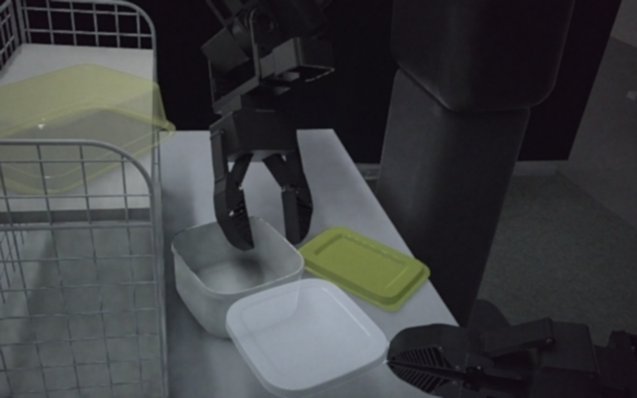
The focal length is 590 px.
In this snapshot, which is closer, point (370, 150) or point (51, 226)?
point (51, 226)

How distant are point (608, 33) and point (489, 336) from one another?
1.77 meters

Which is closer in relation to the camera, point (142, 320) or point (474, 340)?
point (474, 340)

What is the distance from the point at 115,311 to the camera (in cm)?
43.8

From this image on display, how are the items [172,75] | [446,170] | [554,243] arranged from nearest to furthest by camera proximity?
[446,170] → [172,75] → [554,243]

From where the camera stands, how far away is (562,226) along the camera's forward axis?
7.032ft

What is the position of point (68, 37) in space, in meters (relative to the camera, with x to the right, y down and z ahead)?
(-0.647, -0.417, 1.529)

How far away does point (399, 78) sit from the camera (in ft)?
2.75

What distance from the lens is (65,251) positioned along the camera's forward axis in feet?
2.15

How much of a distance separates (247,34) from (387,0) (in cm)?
114.2

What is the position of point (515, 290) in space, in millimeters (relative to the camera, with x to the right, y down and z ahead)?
(593, 276, 1777)

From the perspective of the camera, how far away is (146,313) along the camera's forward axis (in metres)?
0.58

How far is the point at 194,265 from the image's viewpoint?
0.67 m

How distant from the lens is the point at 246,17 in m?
0.63

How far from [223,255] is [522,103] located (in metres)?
0.40

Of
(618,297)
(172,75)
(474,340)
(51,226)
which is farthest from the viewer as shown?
(618,297)

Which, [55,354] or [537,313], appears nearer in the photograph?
[55,354]

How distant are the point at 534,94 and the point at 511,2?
0.400 ft

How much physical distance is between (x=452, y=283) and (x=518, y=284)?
103.6 cm

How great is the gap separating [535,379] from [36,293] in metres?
0.47

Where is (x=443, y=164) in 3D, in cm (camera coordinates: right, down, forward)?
(16.0, -4.4, 75.9)

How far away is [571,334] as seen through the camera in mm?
450

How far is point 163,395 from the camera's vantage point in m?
0.49
